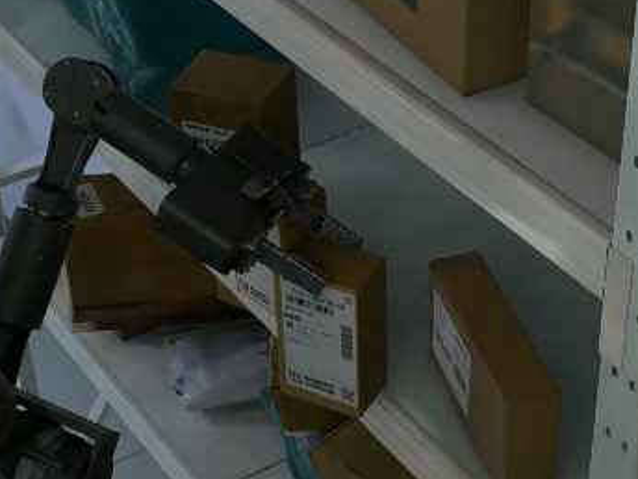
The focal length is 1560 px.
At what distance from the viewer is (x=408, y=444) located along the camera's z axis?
144.6 cm

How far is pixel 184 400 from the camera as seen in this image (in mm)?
2190

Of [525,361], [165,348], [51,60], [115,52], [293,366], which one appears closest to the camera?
[525,361]

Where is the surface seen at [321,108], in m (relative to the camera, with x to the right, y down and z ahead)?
(0.003, -0.159, 1.896)

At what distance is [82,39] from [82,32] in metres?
0.02

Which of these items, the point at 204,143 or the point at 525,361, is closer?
the point at 525,361

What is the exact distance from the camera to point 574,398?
1.47 metres

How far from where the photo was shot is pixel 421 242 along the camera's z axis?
1.67 m

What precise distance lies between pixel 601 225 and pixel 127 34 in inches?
34.93

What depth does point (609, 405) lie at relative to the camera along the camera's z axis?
1134 mm

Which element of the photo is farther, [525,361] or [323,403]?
[323,403]

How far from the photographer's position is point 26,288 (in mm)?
1441

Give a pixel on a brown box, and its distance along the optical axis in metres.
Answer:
(497, 424), 1.321 metres

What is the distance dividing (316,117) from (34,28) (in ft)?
1.46

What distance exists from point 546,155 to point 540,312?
1.448ft

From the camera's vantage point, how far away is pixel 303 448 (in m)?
1.96

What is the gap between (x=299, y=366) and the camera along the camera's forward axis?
143.2 centimetres

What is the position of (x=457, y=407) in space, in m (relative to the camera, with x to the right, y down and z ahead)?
(0.129, 0.156, 1.444)
